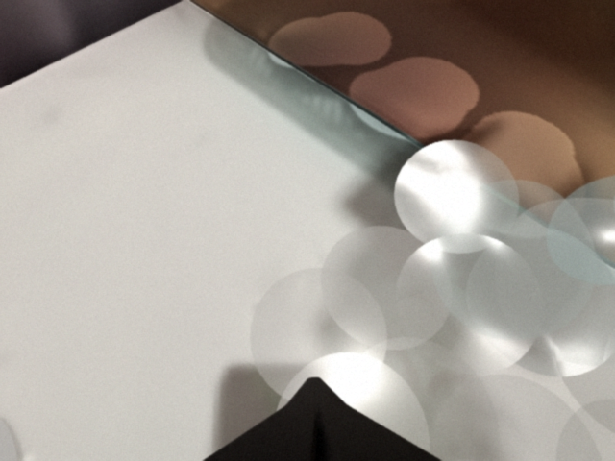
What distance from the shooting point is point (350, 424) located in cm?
6.8

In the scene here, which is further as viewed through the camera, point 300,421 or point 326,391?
point 326,391

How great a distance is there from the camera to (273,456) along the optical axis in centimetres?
5.3

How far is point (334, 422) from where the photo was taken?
0.226 feet

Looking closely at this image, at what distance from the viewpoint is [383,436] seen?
0.200 ft

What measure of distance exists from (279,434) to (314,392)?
0.032 m

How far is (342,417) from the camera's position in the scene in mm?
72

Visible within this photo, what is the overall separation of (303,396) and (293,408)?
0.011m

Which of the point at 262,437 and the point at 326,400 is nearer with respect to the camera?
the point at 262,437

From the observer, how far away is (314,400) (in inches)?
3.32

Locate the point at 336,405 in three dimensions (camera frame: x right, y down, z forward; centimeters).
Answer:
(0.7, 4.1, 8.0)

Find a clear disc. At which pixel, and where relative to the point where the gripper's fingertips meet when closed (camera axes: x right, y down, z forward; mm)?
[517,432], offset (77, 21, 15)

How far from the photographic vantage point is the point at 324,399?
0.282 feet

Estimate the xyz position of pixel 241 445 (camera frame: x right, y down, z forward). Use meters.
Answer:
(-0.011, 0.036, 0.057)

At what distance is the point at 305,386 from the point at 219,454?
0.049 metres

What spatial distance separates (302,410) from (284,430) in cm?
1.3

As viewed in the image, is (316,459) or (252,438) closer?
(252,438)

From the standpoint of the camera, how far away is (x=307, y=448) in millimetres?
56
